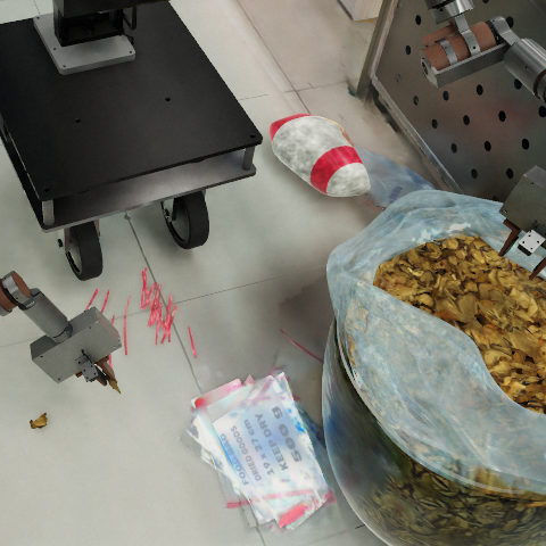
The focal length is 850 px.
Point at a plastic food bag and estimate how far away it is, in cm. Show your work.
Location: (283, 478)
Edge pixels: (238, 392), (294, 502)
Size in the image = √((294 − 238)² + (502 − 392)²) = 123 px
True size ≈ 25.2 cm
Depth = focal length × true size ÷ size in the image = 850 × 25.2 ÷ 123 = 174.1 cm
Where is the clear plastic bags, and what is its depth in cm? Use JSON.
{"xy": [233, 385], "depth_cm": 179.2}
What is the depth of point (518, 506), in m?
1.304
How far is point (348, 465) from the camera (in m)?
1.474
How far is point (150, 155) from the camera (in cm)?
164.9
